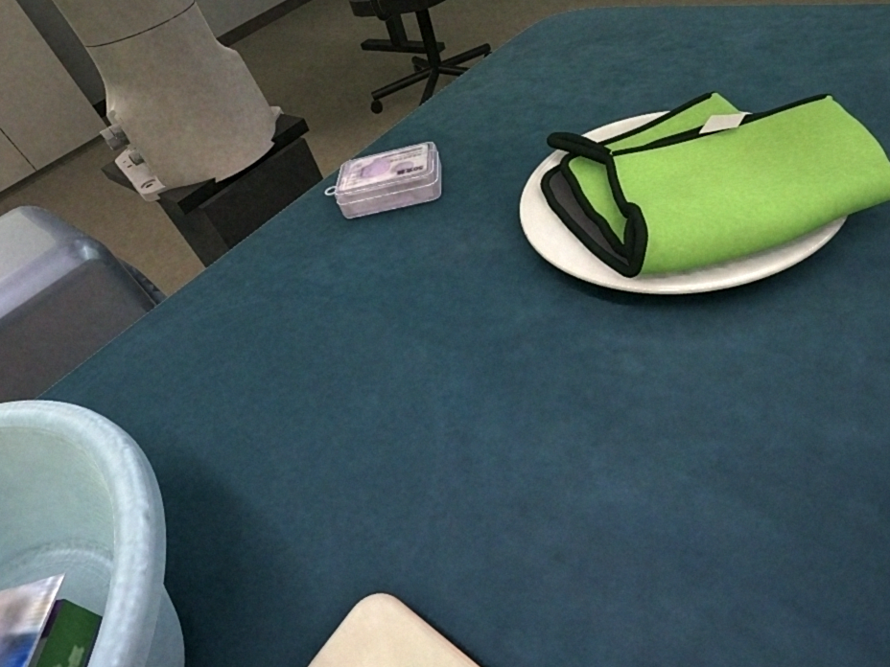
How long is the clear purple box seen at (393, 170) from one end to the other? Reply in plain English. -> 10 centimetres.
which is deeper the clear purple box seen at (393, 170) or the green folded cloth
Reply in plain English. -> The clear purple box is the farther one.
